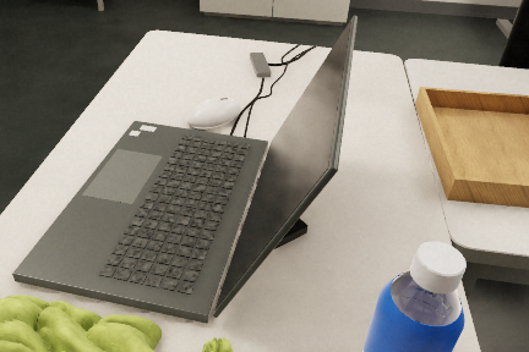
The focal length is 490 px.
Prompt: Longest visible extent of the white computer mouse? Round it. Reply in plain English.
Response: Roughly 4 inches at its longest.

